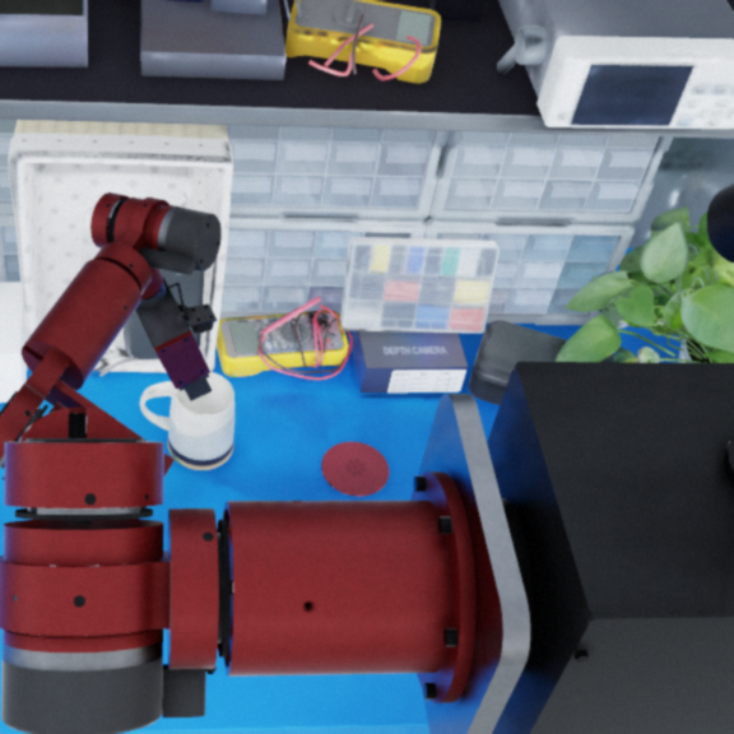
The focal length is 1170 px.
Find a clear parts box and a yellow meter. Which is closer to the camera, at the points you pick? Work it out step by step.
Clear parts box: at (404, 297), depth ≈ 155.4 cm
Yellow meter: at (414, 52), depth ≈ 124.4 cm
Depths: 124.4 < 155.4
Closer to the camera: yellow meter
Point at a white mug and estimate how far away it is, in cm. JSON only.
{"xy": [214, 445], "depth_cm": 143.6}
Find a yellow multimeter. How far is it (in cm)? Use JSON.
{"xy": [235, 358], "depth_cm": 154.9}
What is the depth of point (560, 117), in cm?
120.8
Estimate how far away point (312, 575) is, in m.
0.678
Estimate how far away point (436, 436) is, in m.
0.756
